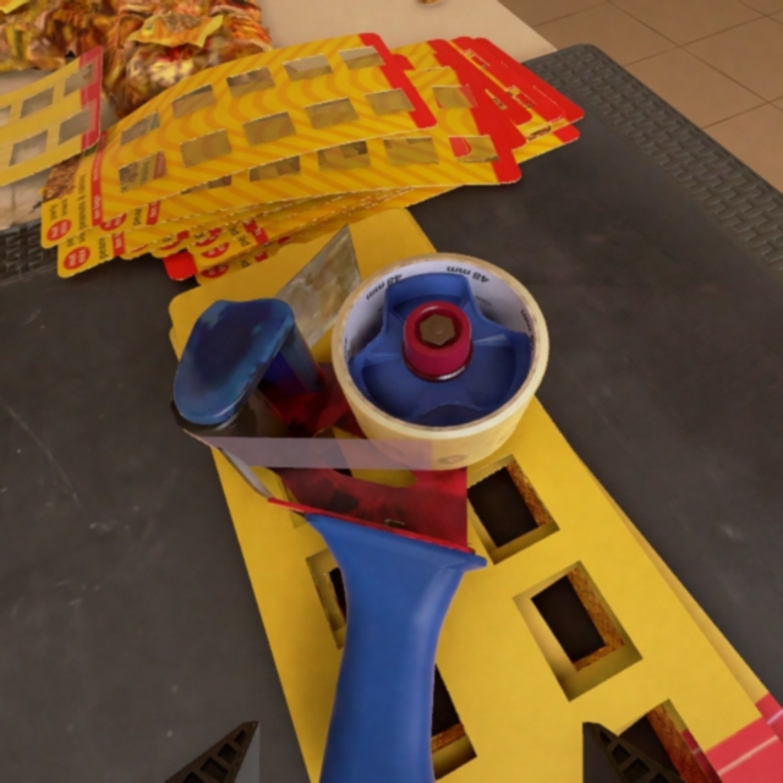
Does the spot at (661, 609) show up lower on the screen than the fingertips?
no
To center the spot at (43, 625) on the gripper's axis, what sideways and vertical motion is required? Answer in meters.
left by 0.184 m, down by 0.017 m
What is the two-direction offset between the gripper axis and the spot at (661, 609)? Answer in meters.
right by 0.103 m, up by 0.012 m
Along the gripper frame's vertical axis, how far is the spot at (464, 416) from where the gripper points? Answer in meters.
up by 0.091 m
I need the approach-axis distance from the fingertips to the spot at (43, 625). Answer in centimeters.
around 8.7 cm
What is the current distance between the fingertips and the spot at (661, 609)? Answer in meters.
around 0.113 m
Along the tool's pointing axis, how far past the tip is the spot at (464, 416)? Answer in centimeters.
around 5.2 cm
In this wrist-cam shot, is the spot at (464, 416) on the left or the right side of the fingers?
right
